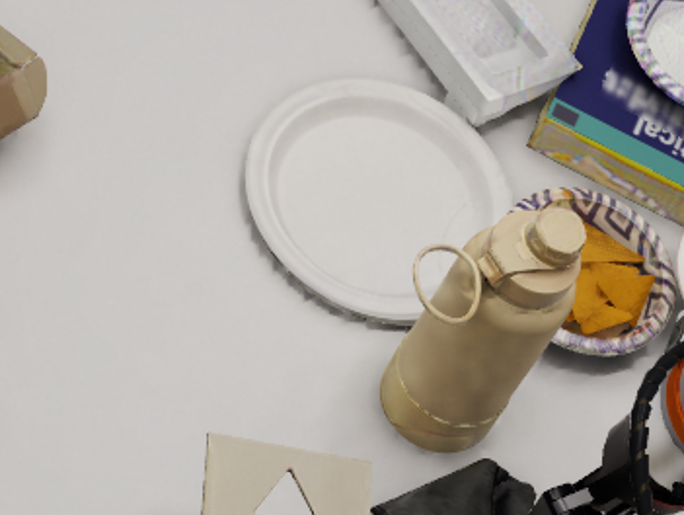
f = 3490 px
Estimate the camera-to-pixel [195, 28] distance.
approximately 9.2 feet

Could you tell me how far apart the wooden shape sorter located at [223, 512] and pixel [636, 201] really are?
approximately 1.9 feet

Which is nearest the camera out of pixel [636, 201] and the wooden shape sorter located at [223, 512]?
the wooden shape sorter located at [223, 512]

